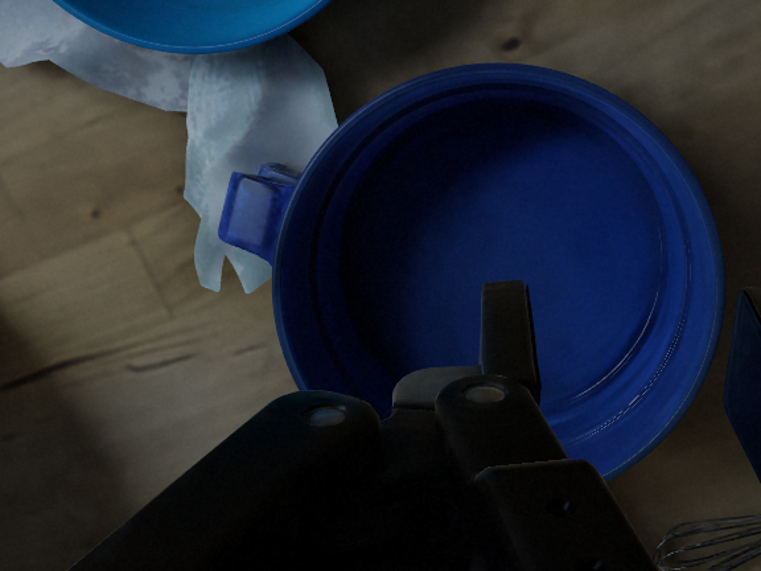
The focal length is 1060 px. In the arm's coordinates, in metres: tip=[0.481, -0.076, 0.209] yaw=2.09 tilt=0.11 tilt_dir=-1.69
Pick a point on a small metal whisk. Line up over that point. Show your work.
Small metal whisk: pixel (658, 550)
Spot straight below the gripper: (596, 181)
Offset right in the picture ≈ 0.030 m
Offset up in the picture ≈ -0.128 m
Picture right, in the arm's axes = (cos(yaw), sin(yaw)) = (cos(2.09), sin(2.09)) = (-0.496, 0.868)
Picture up, in the arm's axes = (-sin(yaw), cos(yaw)) = (-0.868, -0.496)
Move = offset right × picture right + offset up × picture up = 0.030 × (-0.496, 0.868) + (-0.128) × (-0.868, -0.496) = (0.096, 0.090) m
Target = tip + move = (0.481, -0.076) + (0.096, 0.090) = (0.577, 0.014) m
Distance to move = √(0.096² + 0.090²) = 0.132 m
Lined up before moving (within 0.02 m)? 0.132 ≥ 0.02, so no
